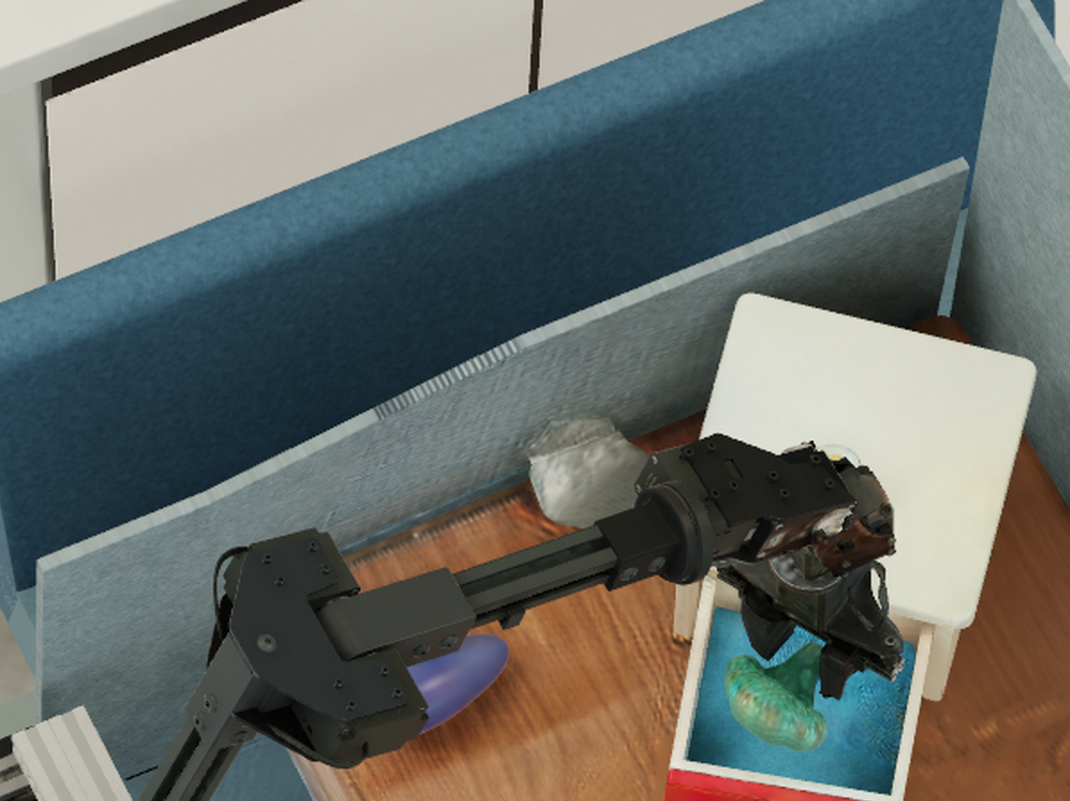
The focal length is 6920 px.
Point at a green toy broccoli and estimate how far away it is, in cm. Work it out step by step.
Position in the image: (776, 696)
Edges: (729, 701), (813, 696)
Span in the image = sqrt((813 - 729)^2 + (701 - 696)^2) = 84 px
Physical span ≈ 4.0 cm
Depth = focal length * physical span / span in the image = 6920 * 4.0 / 84 = 329.5 cm
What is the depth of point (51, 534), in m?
3.594
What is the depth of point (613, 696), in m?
3.383
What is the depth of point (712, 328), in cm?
341.0
